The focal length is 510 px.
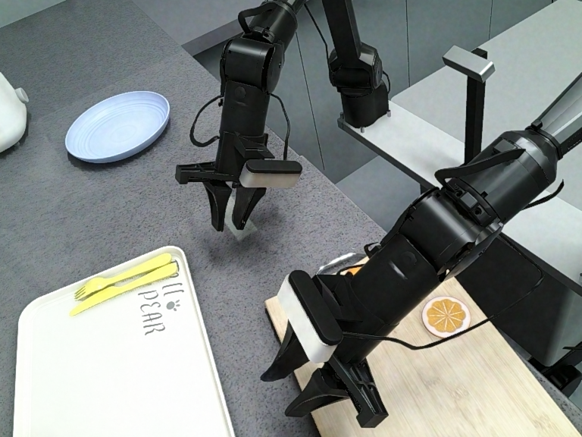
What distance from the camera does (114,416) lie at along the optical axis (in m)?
0.626

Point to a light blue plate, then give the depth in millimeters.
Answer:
(107,120), 1097 millimeters

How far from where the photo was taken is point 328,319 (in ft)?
1.300

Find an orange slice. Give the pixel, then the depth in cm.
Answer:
(443, 323), 60.3 cm

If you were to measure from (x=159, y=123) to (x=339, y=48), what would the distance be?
392mm

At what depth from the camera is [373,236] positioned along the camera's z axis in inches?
29.17

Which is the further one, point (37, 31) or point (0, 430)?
point (37, 31)

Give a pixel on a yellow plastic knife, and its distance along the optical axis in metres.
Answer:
(171, 269), 0.760 metres

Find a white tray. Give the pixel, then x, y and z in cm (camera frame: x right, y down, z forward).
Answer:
[78, 362], at (-28.8, 19.5, 69.1)

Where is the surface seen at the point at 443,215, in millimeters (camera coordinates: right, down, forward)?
(120, -3, 402)

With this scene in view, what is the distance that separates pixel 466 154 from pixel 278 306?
1.478 feet

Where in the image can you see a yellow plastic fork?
(96, 282)

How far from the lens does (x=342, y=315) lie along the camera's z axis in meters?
0.419

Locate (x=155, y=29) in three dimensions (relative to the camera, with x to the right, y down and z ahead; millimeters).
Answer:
(-365, -509, 1375)

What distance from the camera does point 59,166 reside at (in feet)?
3.364

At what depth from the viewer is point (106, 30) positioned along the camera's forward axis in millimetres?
1438

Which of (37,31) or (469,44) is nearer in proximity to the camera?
(37,31)

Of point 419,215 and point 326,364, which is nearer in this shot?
point 419,215

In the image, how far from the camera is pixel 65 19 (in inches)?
61.38

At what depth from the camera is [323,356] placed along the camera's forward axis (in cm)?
39.2

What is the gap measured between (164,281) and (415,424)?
408 mm

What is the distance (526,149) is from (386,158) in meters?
0.636
